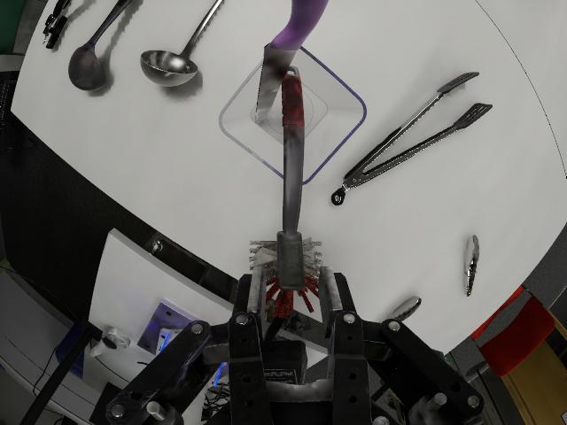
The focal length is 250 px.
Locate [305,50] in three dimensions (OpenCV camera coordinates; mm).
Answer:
(19, -140, 185)

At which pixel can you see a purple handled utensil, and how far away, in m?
[270, 75], 0.218 m

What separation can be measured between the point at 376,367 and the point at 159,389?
0.09 m

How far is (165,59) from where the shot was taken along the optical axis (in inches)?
12.23

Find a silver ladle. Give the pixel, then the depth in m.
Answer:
(155, 61), 0.300 m

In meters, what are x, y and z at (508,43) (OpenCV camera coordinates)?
(0.461, -0.345, 0.274)

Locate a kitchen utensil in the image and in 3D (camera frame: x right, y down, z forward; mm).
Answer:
[284, 253], at (1, 37, 225)

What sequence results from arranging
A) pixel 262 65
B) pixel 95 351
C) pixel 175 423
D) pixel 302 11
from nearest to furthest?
pixel 175 423 → pixel 302 11 → pixel 262 65 → pixel 95 351

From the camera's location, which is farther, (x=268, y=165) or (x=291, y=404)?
(x=268, y=165)

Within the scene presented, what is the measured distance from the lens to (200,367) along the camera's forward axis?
0.09 m

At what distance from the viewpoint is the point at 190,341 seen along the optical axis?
0.09m

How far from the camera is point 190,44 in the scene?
1.005 feet

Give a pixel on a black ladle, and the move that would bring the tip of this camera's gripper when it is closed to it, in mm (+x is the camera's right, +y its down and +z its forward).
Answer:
(81, 78), offset (-331, -255, 127)

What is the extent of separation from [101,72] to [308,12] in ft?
1.20

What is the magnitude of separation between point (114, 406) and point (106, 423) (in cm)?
111.4

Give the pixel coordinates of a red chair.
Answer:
(508, 343)

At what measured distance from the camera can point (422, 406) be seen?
0.199ft

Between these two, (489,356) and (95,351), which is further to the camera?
(489,356)

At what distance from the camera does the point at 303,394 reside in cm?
6.7

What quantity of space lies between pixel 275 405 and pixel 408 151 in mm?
409

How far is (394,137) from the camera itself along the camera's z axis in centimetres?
35.1

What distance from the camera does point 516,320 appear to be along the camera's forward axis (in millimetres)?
936
